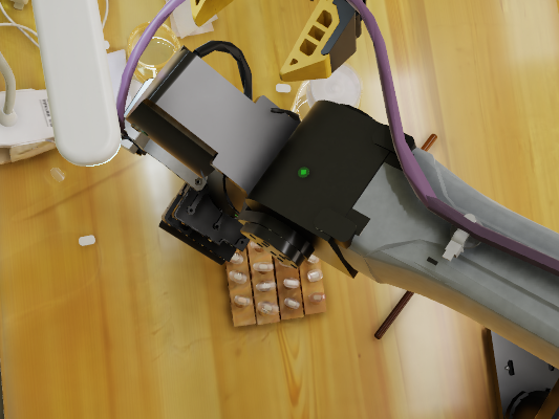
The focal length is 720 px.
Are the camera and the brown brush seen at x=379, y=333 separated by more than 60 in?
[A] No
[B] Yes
A
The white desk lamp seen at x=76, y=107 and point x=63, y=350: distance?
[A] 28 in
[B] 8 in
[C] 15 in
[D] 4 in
C
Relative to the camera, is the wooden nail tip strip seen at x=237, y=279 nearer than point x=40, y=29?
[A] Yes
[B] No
B
